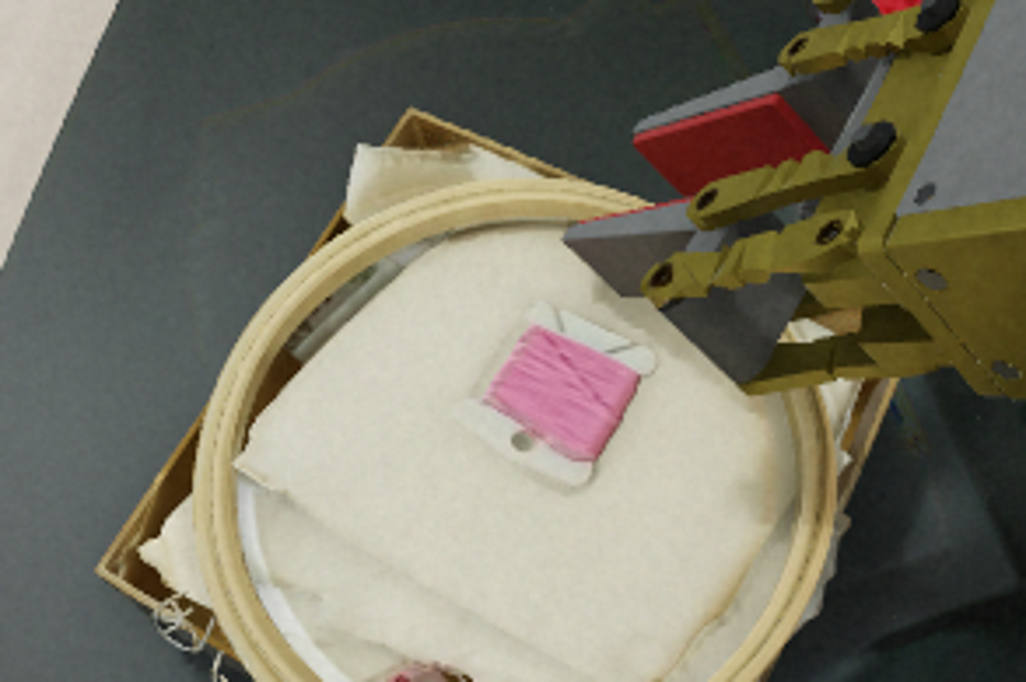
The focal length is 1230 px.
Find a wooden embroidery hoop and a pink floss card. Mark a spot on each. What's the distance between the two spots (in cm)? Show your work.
Wooden embroidery hoop: pixel (246, 631), depth ≈ 27.9 cm
Pink floss card: pixel (548, 393), depth ≈ 29.8 cm
Offset across the image ≈ 9.0 cm
Depth offset = 29.8 - 27.9 = 1.9 cm
Straight-line distance = √(offset across the image² + depth offset²) = √(9.0² + 1.9²) = 9.2 cm
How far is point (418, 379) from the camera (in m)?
0.309
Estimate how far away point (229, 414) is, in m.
0.305
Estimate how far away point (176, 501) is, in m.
0.321
